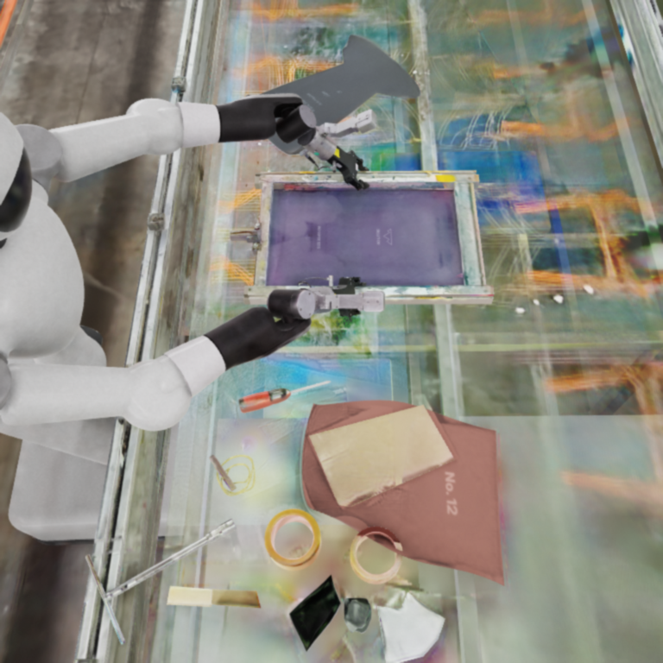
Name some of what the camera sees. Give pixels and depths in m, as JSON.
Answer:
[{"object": "white scrap", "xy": [411, 627], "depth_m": 1.208}, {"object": "reddish-brown sheet", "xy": [439, 533], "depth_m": 1.285}]

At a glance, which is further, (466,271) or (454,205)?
(454,205)

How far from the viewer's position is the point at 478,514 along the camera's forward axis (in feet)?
4.277

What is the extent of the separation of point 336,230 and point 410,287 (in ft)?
0.839

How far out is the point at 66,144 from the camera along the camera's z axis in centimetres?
123.0

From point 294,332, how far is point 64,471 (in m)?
1.006

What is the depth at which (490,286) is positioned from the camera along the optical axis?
151.2cm

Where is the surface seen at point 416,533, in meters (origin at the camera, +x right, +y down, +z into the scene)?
(0.167, 0.398, 1.279)

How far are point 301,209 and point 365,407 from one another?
0.562 metres

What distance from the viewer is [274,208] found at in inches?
65.95

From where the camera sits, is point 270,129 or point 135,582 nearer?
point 135,582

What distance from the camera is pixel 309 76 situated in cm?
191.1

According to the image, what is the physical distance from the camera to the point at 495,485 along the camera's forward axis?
52.40 inches

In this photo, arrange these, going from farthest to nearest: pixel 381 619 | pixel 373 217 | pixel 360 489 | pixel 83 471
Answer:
pixel 83 471 → pixel 373 217 → pixel 360 489 → pixel 381 619

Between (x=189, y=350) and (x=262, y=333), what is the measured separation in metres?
0.142

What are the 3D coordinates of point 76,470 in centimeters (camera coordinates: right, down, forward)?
(-73.9, 40.1, 188.4)

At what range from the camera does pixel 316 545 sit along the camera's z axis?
1.231m

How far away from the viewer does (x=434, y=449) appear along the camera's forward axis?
1.367m
